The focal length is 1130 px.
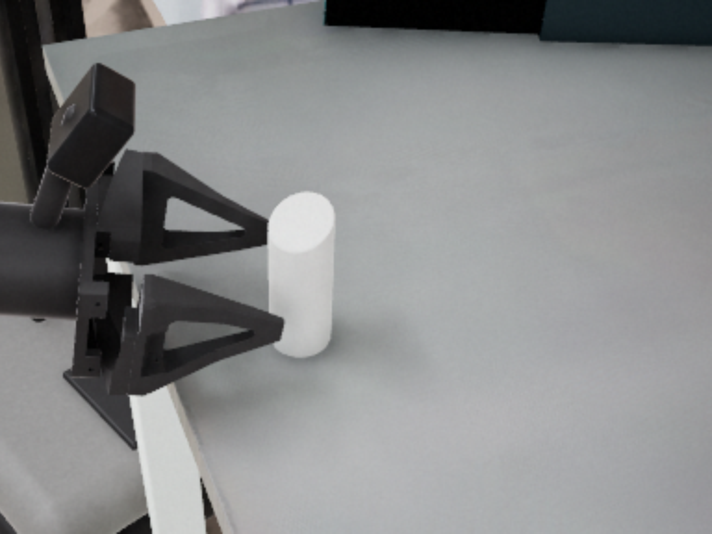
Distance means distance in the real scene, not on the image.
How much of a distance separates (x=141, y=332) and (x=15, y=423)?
2.695 feet

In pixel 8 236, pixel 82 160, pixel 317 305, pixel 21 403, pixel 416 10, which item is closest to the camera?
pixel 82 160

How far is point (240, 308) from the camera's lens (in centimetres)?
55.7

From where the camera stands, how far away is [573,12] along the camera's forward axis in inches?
33.79

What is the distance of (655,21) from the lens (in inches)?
34.08

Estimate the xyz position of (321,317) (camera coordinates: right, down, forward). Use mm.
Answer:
(-18, 27, 603)

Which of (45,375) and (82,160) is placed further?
(45,375)

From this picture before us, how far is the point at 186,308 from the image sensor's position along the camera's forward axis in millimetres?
536

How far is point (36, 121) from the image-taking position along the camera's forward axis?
4.061 feet

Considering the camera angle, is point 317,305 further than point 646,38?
No

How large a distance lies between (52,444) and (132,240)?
30.65 inches

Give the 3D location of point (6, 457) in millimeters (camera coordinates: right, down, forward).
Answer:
(-385, 210, 1257)

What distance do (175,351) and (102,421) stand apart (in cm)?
76.3

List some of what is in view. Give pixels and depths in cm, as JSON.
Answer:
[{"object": "small white cylinder", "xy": [305, 284], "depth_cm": 58.1}]

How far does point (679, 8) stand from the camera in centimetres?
85.8

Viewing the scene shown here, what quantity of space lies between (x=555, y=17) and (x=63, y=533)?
74.7 cm

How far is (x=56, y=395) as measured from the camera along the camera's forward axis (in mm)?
1323

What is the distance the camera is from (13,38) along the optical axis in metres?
1.163
